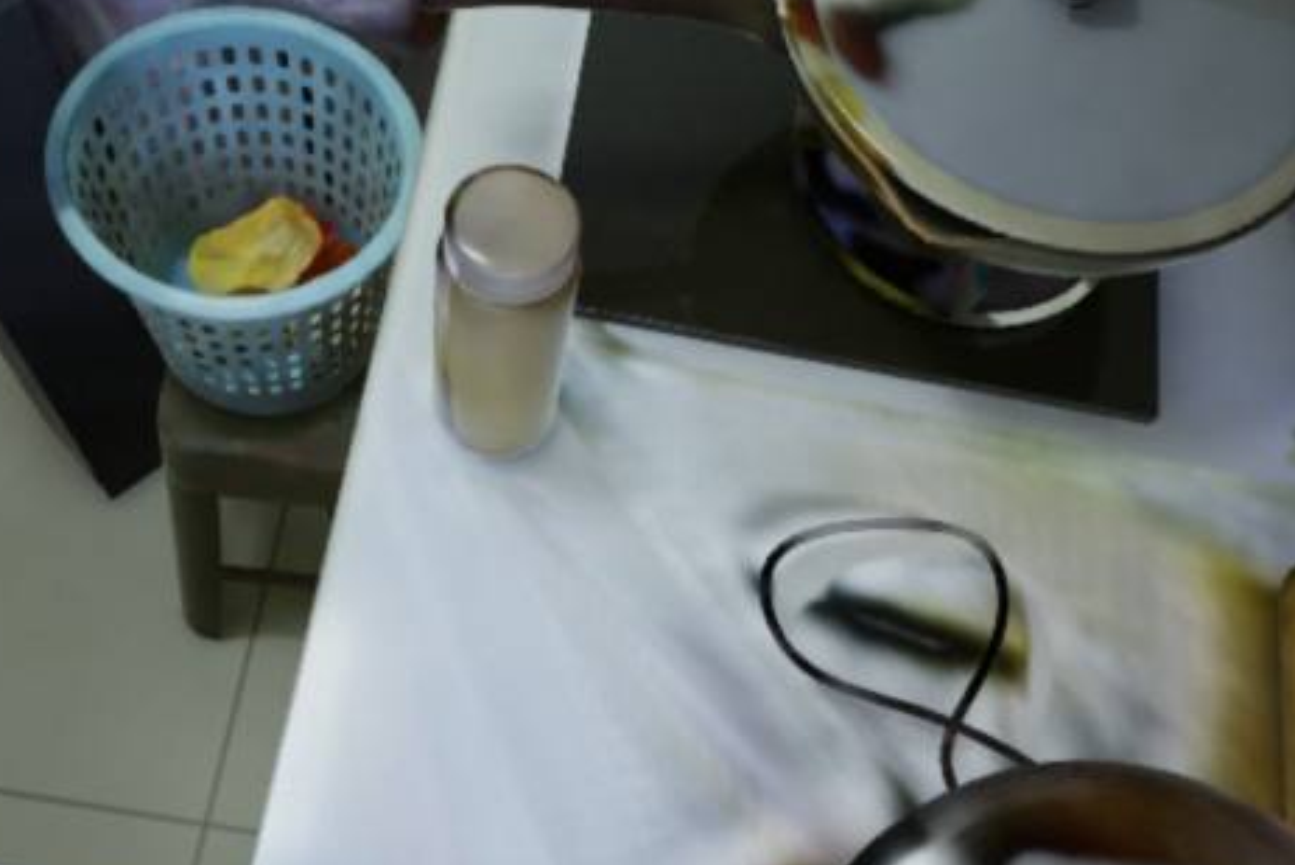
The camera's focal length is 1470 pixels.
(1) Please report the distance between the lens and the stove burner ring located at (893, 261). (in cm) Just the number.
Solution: 94.3
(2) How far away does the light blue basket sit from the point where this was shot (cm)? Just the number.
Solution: 107.8
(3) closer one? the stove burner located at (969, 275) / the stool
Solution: stove burner
